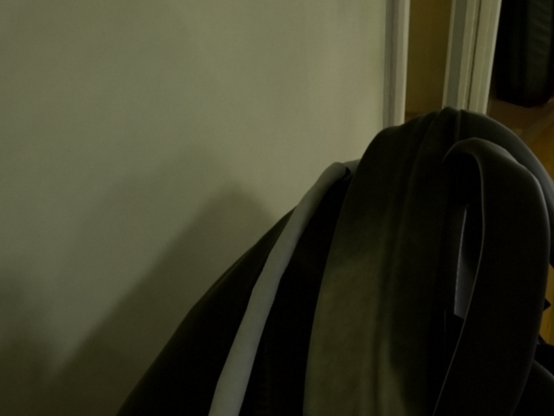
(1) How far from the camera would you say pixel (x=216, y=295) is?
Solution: Looks like 22 cm.
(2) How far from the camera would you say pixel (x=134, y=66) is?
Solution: Looks like 32 cm.
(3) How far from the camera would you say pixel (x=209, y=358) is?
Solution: Looks like 18 cm.
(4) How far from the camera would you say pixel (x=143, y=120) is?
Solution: Looks like 34 cm.
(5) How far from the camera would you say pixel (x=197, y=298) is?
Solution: Looks like 43 cm.
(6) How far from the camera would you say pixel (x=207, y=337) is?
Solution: Looks like 19 cm.
